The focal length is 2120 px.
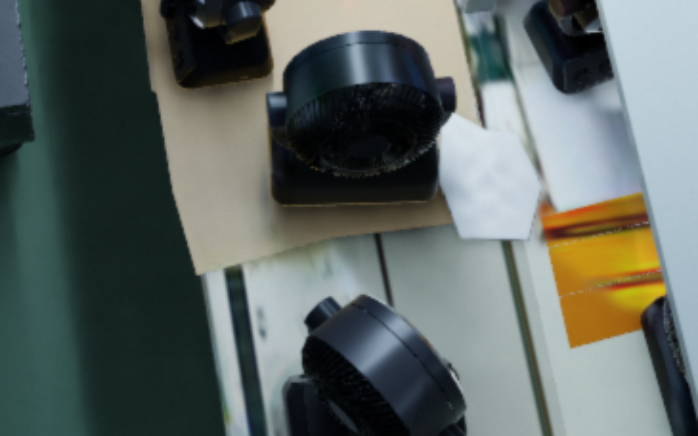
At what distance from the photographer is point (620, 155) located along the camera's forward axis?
2617 mm

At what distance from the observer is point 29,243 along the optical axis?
333.5cm

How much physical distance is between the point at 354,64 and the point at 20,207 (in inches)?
45.12

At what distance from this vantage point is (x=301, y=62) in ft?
7.823

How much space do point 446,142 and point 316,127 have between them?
0.289m

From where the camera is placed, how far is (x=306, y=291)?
2.532 m

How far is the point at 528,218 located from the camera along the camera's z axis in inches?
101.37

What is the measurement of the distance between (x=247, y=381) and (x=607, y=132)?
1.797 ft

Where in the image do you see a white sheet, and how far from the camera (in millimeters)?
[477,201], 2571 millimeters

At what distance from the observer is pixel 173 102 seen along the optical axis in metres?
2.607

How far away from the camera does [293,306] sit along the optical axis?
2.524 metres

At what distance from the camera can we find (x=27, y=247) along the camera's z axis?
333.2 cm

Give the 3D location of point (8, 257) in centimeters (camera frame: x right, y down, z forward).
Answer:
(-52.9, 6.1, 332.5)

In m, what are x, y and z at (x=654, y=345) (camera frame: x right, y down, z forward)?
(0.361, 0.150, 2.495)

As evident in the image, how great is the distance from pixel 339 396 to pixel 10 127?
0.995 m
